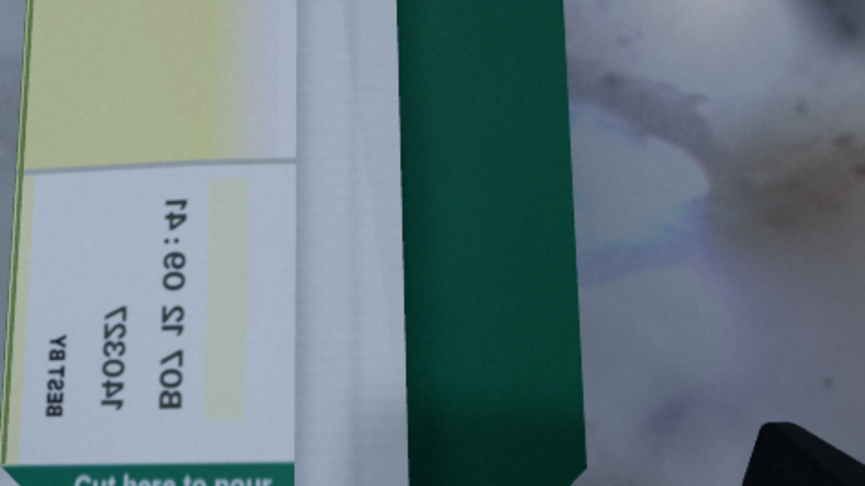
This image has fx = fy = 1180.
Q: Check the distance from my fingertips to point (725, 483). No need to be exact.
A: 8 inches
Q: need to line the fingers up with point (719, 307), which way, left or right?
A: right
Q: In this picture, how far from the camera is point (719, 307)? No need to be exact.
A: 12 inches
